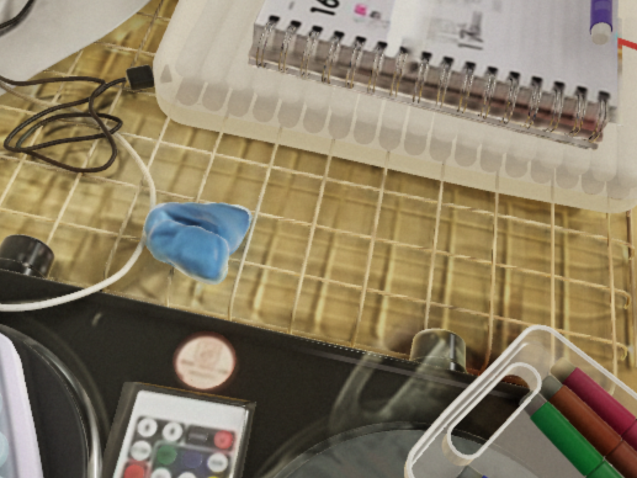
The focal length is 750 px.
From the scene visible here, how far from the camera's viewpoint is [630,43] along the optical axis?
462mm

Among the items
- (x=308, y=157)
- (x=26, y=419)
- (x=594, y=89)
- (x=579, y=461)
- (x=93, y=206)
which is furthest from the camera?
(x=308, y=157)

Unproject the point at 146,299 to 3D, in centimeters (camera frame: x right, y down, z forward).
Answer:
(-9.5, 3.4, 41.2)

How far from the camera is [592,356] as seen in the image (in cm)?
42.6

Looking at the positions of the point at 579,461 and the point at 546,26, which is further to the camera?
the point at 546,26

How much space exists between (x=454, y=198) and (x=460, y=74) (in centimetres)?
9.1

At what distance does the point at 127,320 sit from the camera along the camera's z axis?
1.166 feet

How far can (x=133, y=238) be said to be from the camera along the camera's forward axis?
1.367 ft

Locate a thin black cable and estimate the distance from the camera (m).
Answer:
(49, 160), 0.423 m

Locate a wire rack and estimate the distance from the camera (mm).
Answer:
(433, 250), 430 mm

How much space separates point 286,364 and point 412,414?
0.06m

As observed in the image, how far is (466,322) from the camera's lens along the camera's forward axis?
430 millimetres

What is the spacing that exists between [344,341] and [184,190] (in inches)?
5.48

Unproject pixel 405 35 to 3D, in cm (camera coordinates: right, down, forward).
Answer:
(5.1, -11.8, 43.1)

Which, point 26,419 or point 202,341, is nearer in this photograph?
point 26,419

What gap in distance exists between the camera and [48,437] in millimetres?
310

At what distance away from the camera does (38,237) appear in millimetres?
431

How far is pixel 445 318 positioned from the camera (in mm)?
430

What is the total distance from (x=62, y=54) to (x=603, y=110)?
0.33 metres
